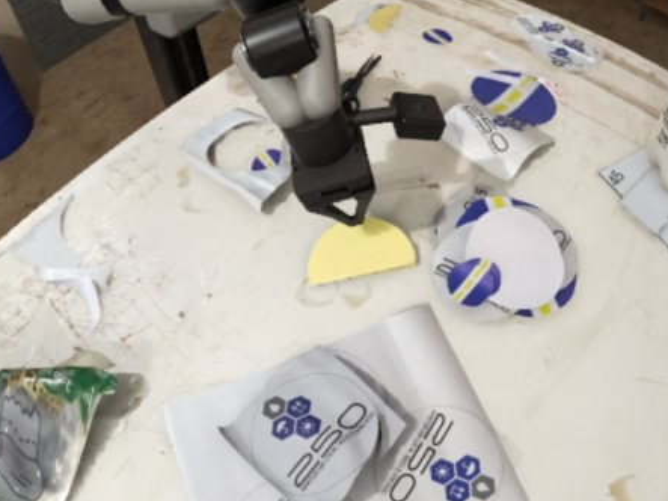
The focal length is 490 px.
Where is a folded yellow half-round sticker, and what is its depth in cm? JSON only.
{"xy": [346, 248], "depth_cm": 53.2}
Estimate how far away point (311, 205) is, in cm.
43.8
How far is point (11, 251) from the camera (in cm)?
61.7
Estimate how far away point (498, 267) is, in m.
0.484
